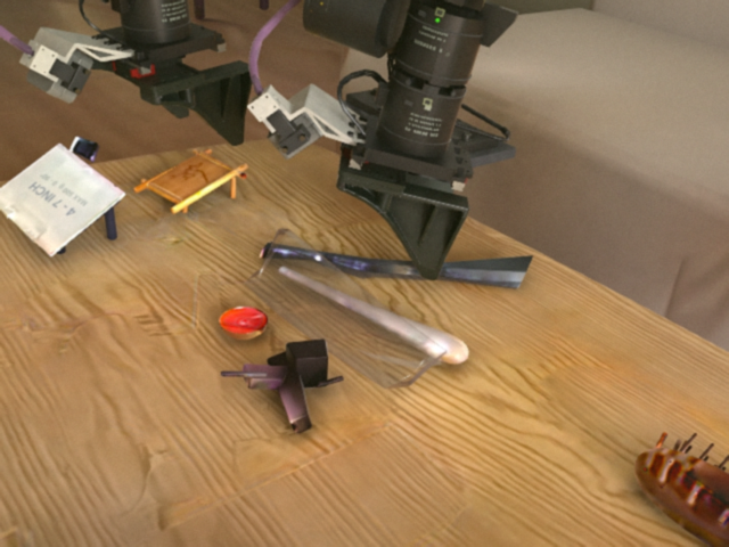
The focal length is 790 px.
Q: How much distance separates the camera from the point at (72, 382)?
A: Approx. 521 mm
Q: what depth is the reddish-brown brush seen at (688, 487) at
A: Approx. 439 mm
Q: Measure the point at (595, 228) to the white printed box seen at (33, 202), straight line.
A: Approx. 686 mm
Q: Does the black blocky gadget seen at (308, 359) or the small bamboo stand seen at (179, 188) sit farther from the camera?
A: The small bamboo stand
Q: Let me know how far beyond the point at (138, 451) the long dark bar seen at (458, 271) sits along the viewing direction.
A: Approx. 191 mm
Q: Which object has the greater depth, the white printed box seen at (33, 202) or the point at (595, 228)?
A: The point at (595, 228)
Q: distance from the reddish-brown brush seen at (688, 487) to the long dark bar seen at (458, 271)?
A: Approx. 272 mm
